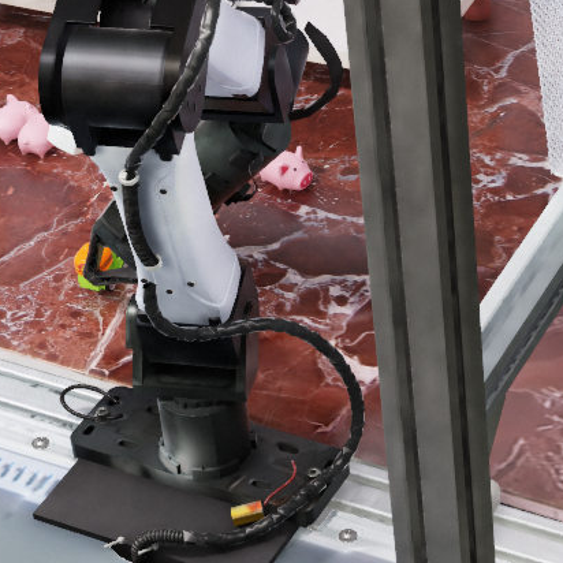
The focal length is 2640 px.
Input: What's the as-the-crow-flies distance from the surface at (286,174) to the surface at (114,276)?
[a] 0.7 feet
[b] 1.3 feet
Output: a
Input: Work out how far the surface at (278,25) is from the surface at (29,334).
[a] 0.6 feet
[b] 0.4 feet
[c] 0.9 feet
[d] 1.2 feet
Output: d
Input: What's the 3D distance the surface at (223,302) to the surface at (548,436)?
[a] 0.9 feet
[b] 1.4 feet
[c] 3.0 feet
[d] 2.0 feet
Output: a
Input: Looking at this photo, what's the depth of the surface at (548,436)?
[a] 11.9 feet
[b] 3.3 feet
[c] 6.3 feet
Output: c
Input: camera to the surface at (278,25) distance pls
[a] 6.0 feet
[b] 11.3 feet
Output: a
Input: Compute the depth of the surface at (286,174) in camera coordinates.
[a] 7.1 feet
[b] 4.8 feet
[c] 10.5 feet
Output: a
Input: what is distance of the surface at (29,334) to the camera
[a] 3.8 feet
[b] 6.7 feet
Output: b
